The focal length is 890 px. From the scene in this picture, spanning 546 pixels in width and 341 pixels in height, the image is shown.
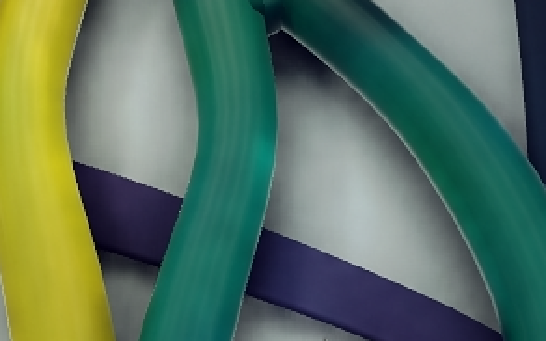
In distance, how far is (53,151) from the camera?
104 millimetres

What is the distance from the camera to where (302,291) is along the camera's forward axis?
0.105m

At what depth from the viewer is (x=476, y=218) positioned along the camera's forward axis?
10.5 cm

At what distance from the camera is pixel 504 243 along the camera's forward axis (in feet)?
0.337

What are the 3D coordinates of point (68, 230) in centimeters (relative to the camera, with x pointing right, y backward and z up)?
(-2.3, -9.9, -0.7)

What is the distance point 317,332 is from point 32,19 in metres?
0.054

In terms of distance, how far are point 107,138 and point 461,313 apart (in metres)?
0.050

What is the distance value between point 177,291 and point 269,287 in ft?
0.044

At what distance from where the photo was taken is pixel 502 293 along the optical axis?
102 millimetres

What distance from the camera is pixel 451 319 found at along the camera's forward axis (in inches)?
4.14

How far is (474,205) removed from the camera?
106 mm

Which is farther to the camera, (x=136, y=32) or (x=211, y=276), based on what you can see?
(x=136, y=32)

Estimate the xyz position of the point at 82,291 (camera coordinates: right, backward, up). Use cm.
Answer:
(-2.1, -9.6, -1.3)

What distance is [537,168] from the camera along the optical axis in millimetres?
112

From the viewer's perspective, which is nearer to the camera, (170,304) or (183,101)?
(170,304)
